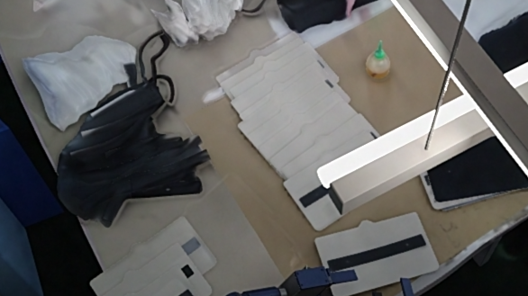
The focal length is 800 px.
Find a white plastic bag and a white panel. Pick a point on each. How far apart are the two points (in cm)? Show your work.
White plastic bag: at (75, 95), depth ≈ 223.3 cm
White panel: at (299, 164), depth ≈ 215.9 cm
Gap across the image ≈ 64.8 cm
Depth gap = 223.3 - 215.9 = 7.4 cm
Total distance = sqrt(gap across the image^2 + depth gap^2) = sqrt(64.8^2 + 7.4^2) = 65.2 cm
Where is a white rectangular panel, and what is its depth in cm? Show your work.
Pixel: (408, 258)
Opposite edges: (367, 220), (386, 285)
Size in the image = sqrt((386 - 367)^2 + (285 - 220)^2) = 68 px
True size ≈ 16.9 cm
Distance = focal length * true size / size in the image = 800 * 16.9 / 68 = 198.8 cm
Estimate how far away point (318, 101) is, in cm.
227.0
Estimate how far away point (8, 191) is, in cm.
265.4
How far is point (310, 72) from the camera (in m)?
2.319
